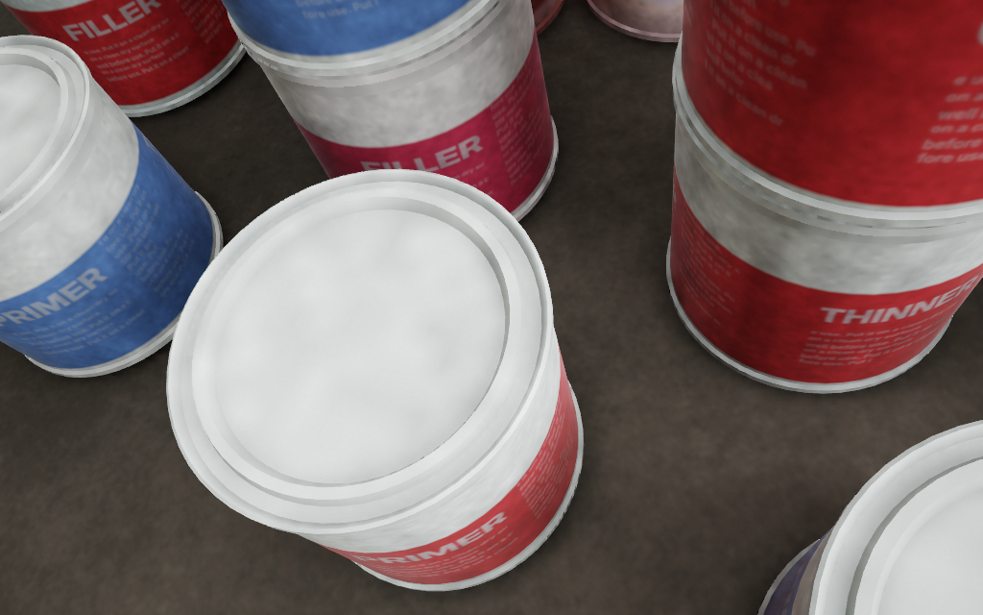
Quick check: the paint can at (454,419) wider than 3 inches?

Yes

